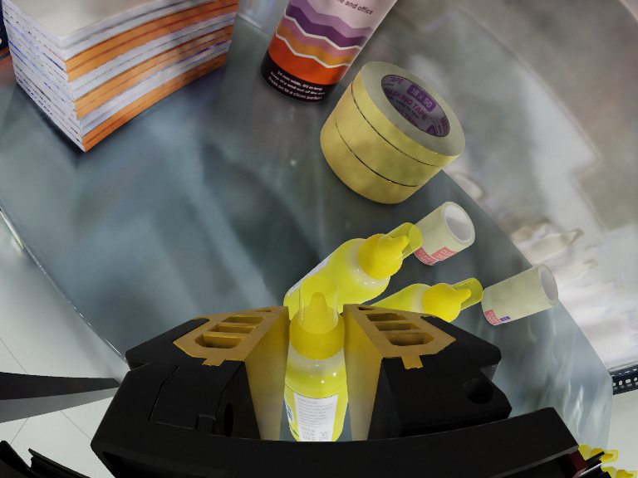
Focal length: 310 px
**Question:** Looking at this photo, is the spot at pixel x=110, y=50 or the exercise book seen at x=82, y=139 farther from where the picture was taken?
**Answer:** The exercise book seen at x=82, y=139 is the more distant one.

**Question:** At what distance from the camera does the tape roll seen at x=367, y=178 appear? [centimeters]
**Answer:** The camera is 27.7 centimeters from the tape roll seen at x=367, y=178.

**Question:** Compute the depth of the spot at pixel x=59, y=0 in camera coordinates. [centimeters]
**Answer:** It's roughly 12.4 centimeters from the lens.

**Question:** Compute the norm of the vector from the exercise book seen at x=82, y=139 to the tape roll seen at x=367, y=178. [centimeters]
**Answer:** 24.4 centimeters or so.

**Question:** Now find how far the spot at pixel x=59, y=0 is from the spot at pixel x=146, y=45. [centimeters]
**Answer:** Around 8.8 centimeters, point to point.

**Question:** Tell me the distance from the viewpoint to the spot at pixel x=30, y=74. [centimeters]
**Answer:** 16.0 centimeters from the camera.

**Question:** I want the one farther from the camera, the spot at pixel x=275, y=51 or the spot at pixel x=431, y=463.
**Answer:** The spot at pixel x=275, y=51, I'd say.

